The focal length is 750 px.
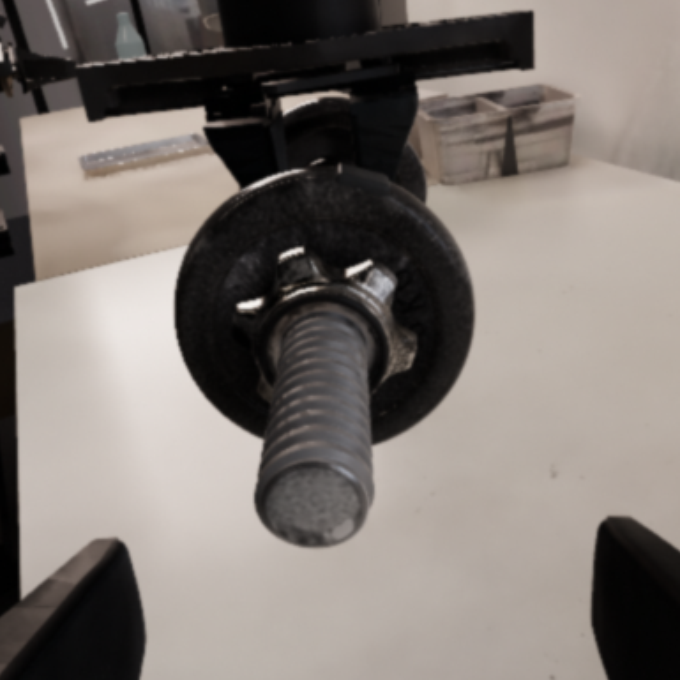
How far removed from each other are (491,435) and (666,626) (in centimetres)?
38.2

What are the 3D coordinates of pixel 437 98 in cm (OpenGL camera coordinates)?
(14.1, 35.0, -109.8)

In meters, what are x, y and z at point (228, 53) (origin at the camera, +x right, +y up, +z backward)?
(-0.037, 0.096, -0.257)

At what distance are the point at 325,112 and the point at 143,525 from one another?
0.25 metres

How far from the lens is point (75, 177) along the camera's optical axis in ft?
4.37

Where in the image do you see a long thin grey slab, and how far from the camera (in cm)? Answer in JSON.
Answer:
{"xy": [184, 147], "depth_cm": 143.7}

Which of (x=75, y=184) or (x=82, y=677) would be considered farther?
(x=75, y=184)

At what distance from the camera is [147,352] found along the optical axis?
65.0 centimetres

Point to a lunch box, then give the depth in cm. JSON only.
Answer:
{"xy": [525, 112], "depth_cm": 94.8}

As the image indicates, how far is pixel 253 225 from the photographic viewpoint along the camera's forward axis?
215 millimetres

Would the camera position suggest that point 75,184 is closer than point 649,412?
No

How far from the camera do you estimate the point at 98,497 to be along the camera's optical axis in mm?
468

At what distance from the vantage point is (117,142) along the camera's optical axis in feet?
5.22

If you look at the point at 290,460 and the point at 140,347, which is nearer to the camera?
the point at 290,460

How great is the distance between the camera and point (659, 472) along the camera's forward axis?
0.41m

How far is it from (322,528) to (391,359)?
77 millimetres

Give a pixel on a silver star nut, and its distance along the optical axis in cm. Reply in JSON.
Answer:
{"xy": [391, 348], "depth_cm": 21.3}

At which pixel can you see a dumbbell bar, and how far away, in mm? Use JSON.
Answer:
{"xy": [297, 500], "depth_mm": 147}

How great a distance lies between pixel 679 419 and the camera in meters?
0.46

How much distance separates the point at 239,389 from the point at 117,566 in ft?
0.43

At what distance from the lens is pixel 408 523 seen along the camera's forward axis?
40.5 cm
